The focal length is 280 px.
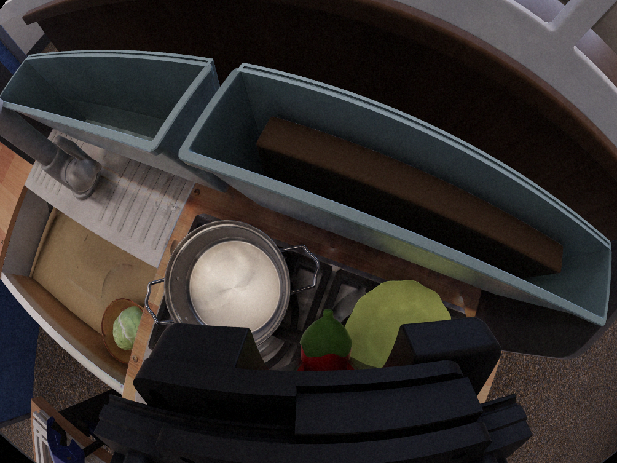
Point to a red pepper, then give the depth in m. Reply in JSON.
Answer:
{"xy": [330, 339], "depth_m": 0.124}

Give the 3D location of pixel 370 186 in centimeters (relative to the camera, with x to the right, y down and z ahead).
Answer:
(3.0, -2.2, 13.1)

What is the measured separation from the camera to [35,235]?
1.042 feet

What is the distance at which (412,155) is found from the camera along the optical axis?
12.6 centimetres

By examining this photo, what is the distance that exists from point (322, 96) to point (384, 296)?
162mm

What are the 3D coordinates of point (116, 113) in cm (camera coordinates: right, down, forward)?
(-18.1, -11.0, 20.0)

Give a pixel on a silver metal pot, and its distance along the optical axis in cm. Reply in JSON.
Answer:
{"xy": [252, 272], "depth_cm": 22.3}

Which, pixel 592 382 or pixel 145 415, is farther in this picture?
pixel 592 382

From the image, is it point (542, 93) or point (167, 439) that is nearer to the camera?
point (167, 439)

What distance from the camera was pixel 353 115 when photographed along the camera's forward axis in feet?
0.379

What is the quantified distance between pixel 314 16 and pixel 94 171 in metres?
0.272

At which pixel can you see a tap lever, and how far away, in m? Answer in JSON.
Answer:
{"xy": [77, 172], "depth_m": 0.213}

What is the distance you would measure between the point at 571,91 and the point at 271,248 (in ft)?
0.645

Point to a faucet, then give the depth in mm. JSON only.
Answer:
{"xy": [34, 148], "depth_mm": 168}

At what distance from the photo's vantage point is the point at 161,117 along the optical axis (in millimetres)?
182

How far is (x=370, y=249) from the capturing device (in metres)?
0.263

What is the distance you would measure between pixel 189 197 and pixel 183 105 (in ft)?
0.584

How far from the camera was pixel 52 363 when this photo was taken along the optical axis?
0.661m

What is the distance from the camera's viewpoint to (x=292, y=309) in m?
0.223

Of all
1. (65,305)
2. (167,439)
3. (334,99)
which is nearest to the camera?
(167,439)

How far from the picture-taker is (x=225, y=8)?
0.215 m
